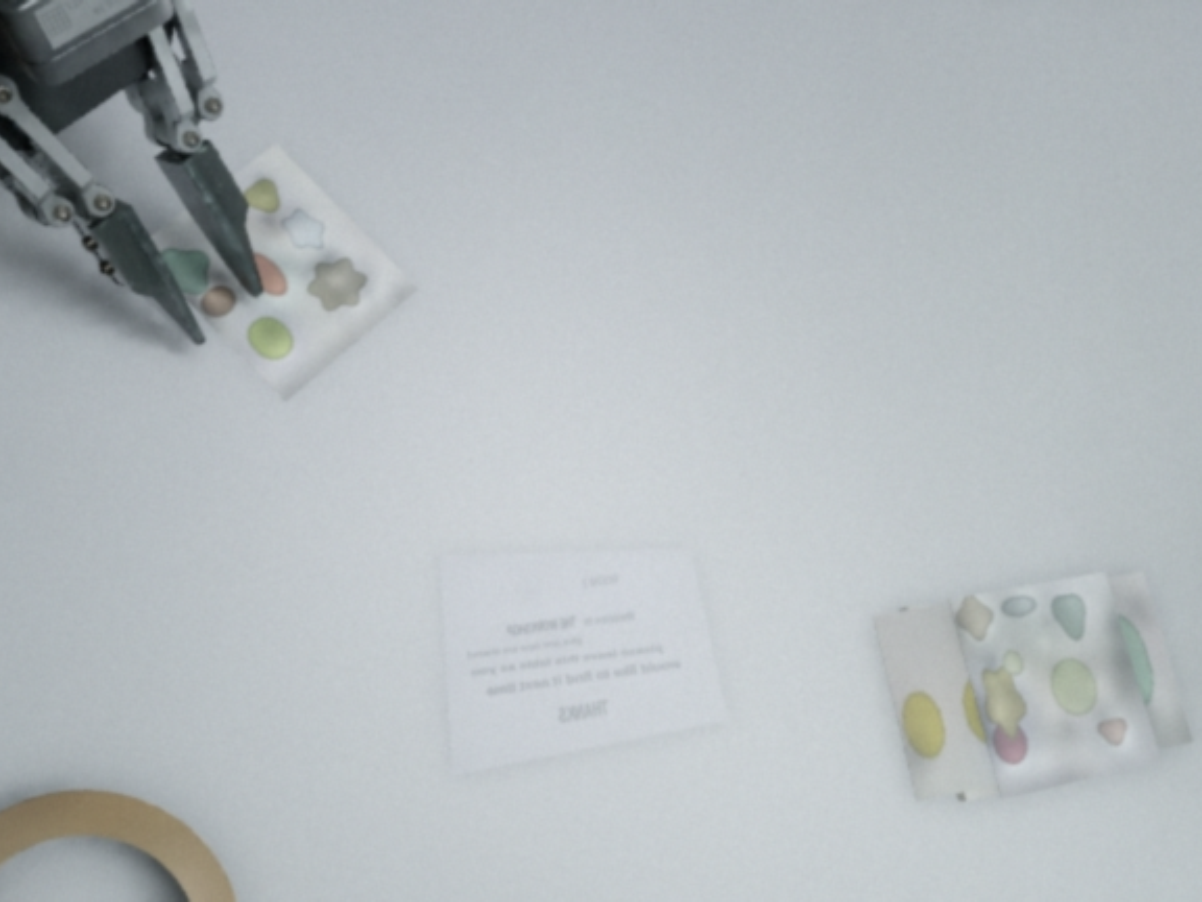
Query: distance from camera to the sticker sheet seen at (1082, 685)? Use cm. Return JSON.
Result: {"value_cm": 47.0}
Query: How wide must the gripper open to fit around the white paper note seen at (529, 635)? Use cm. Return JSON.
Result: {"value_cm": 7.2}
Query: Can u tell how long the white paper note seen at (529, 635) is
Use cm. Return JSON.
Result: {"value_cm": 10.3}
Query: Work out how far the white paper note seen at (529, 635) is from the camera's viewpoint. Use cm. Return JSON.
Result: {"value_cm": 42.7}
